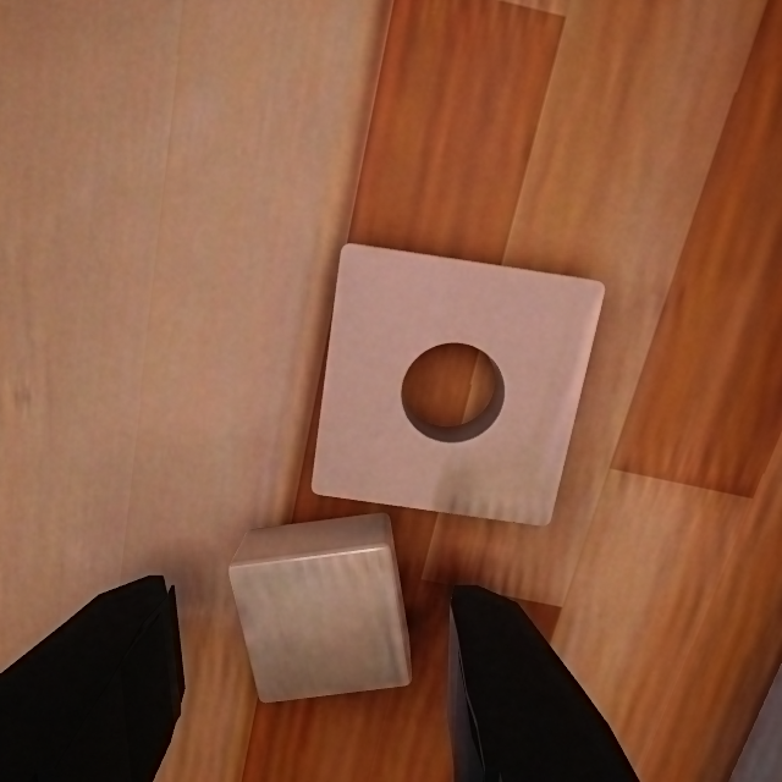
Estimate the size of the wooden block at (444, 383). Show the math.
Physical span ≈ 4.4 cm
Opposite edges: (326, 367), (578, 403)
Span in pixels = √((578 - 326)² + (403 - 367)²) = 255 px
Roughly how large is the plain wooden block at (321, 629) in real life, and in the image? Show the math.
Physical span ≈ 3.2 cm
Opposite edges: (308, 521), (330, 695)
Span in pixels = √((330 - 308)² + (695 - 521)²) = 175 px
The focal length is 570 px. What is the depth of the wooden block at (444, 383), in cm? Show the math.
Distance from the camera = focal length × physical span / span in pixels = 570 × 4.4 / 255 = 9.8 cm
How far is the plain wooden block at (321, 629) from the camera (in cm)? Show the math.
Distance from the camera = focal length × physical span / span in pixels = 570 × 3.2 / 175 = 10.4 cm
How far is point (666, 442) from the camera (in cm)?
11.0
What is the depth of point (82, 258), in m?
0.102
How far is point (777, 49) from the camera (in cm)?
9.3
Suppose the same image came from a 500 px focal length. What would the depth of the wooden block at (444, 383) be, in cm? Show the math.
Distance from the camera = focal length × physical span / span in pixels = 500 × 4.4 / 255 = 8.6 cm
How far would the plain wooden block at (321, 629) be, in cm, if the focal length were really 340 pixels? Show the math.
Distance from the camera = focal length × physical span / span in pixels = 340 × 3.2 / 175 = 6.2 cm
